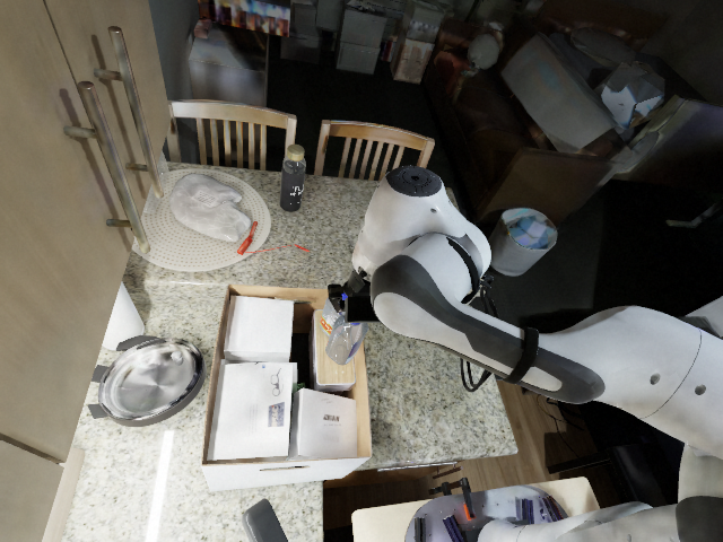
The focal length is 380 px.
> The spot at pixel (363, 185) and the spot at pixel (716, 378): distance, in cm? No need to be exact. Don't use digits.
one hundred twenty centimetres
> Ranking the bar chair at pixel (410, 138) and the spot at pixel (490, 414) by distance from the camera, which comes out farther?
the bar chair at pixel (410, 138)
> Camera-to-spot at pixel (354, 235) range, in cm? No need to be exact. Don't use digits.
one hundred twenty-seven centimetres
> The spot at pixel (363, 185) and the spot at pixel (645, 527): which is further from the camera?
the spot at pixel (363, 185)
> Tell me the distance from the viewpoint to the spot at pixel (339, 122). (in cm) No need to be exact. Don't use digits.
one hundred forty-six centimetres
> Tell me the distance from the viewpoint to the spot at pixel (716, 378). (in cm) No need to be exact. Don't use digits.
thirty-four centimetres
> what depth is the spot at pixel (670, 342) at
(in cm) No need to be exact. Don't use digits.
thirty-six centimetres
